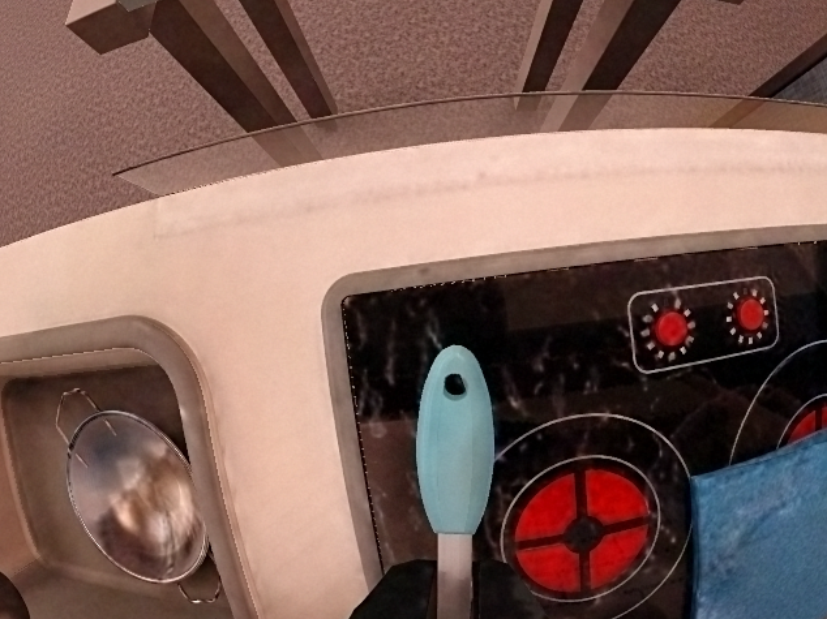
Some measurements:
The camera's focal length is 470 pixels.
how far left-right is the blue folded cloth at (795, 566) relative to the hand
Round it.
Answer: right 15 cm
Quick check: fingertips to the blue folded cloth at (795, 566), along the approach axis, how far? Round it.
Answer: 3 cm
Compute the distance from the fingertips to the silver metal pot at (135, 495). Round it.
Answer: 21 cm
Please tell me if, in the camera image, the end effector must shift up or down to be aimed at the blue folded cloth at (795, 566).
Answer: down
